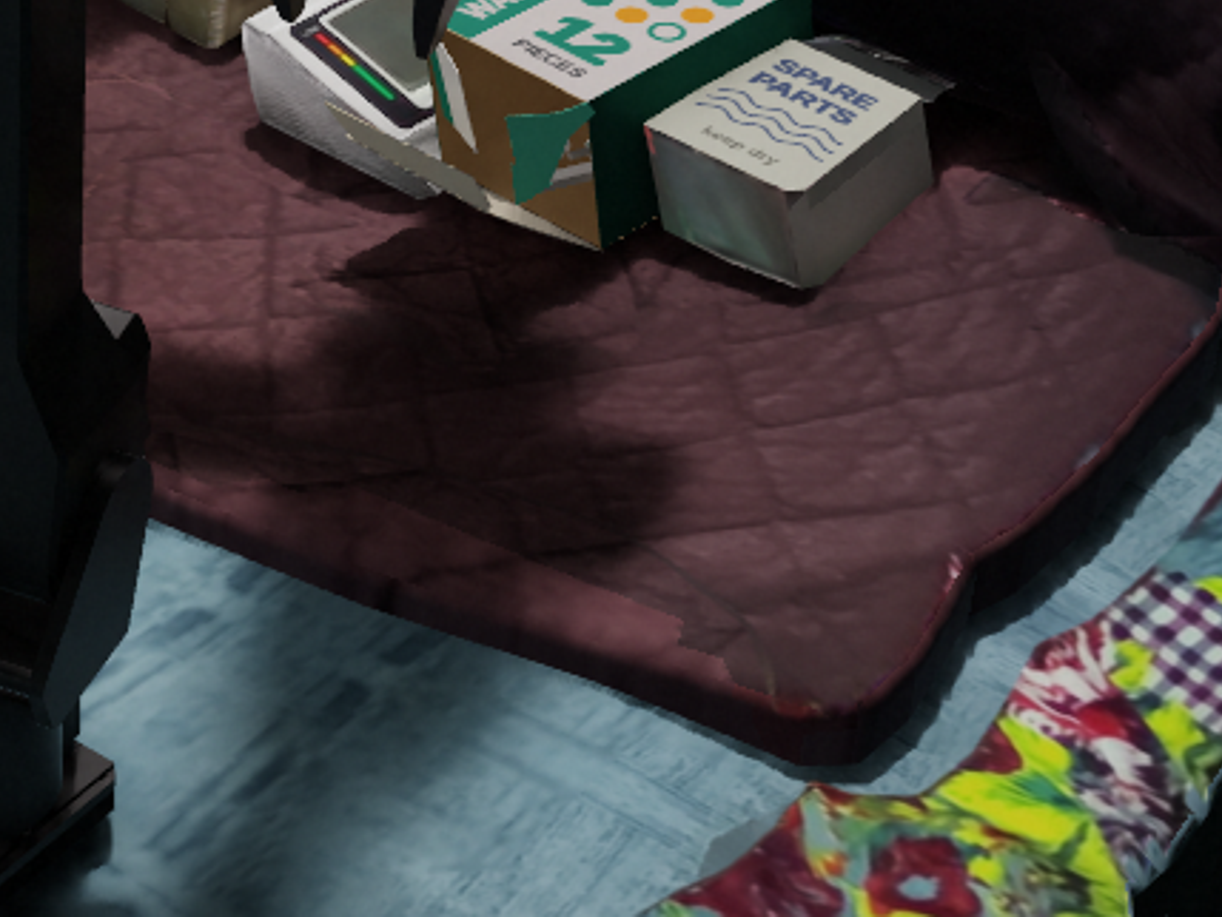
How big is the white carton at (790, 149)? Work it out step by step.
True span ≈ 9.3 cm
Opposite edges: (677, 102), (913, 200)
Span in the image = √((913 - 677)² + (200 - 102)²) = 256 px
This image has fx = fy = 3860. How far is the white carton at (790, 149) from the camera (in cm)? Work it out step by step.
Depth = focal length × true span / span in the image = 3860 × 9.3 / 256 = 140.2 cm
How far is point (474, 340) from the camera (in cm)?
131.7
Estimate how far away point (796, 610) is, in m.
1.193
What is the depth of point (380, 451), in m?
1.267
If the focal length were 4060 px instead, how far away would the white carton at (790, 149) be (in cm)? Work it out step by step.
Depth = focal length × true span / span in the image = 4060 × 9.3 / 256 = 147.5 cm
